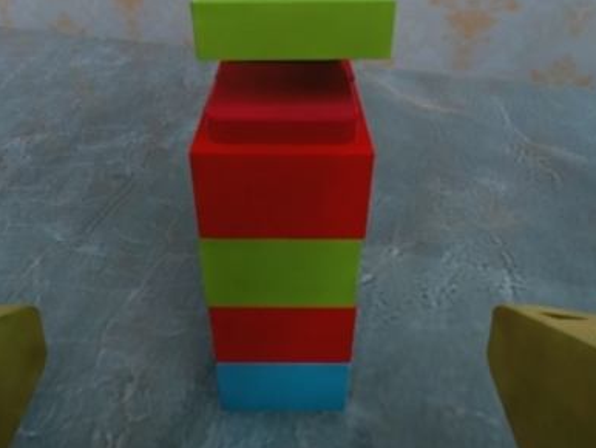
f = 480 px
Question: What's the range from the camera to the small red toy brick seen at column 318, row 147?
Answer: about 8.2 cm

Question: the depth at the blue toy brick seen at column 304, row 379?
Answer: about 12.1 cm

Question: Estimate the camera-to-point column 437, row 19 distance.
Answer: about 35.0 cm

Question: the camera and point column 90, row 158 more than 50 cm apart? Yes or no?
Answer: no

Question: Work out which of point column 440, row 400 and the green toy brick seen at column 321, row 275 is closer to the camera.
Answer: the green toy brick seen at column 321, row 275

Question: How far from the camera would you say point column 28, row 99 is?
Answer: about 27.1 cm

